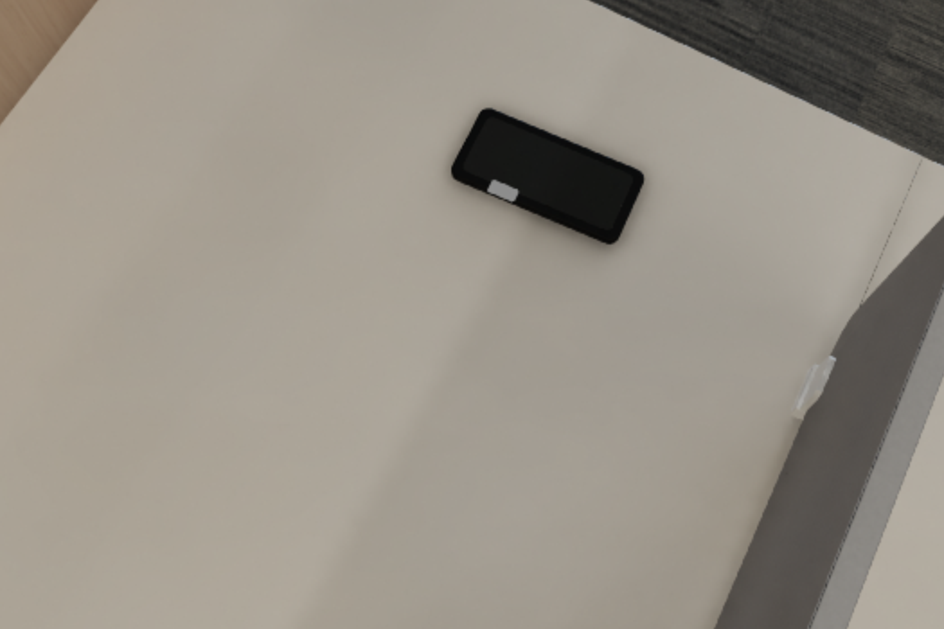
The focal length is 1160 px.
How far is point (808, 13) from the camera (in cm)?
195.7
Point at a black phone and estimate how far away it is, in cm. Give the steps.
Pixel: (527, 159)
Opposite edges: (465, 140), (631, 210)
Span in pixels = sqrt((631 - 465)**2 + (210 - 140)**2) = 180 px
Actual span ~ 15.1 cm
Depth = focal length * actual span / span in pixels = 1160 * 15.1 / 180 = 97.3 cm
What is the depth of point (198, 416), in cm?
88.6
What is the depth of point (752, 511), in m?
0.902
